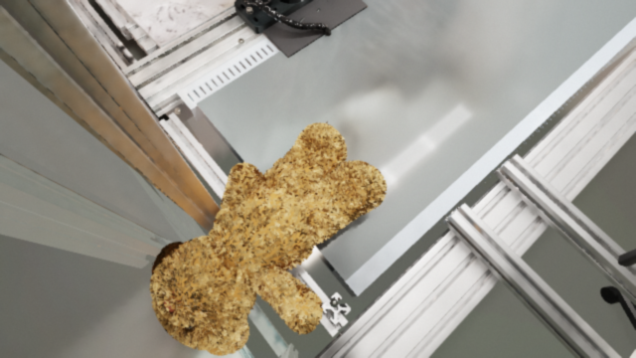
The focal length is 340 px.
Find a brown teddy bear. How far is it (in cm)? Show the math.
Location: (336, 190)
Edge pixels: (188, 347), (349, 160)
Size in pixels = √((349 − 188)² + (347 − 160)²) = 247 px
Physical size ≈ 28.9 cm
Distance = focal length × physical size / size in pixels = 340 × 28.9 / 247 = 39.8 cm
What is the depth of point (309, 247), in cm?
40.9
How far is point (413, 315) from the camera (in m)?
0.45
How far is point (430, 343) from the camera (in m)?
0.43
